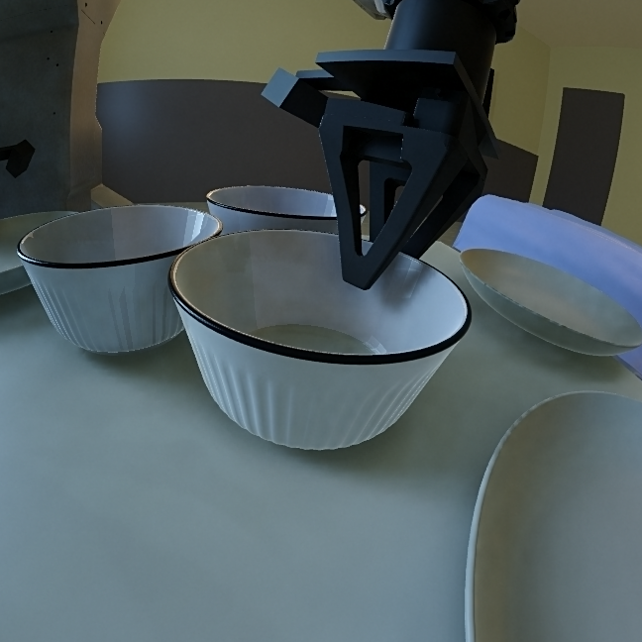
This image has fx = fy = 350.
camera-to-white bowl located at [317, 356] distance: 7.9 cm.
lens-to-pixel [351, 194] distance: 15.1 cm.
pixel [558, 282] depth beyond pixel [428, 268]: 17.3 cm.
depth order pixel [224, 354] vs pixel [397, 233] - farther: Pixel [397, 233].
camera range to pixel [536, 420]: 11.3 cm.
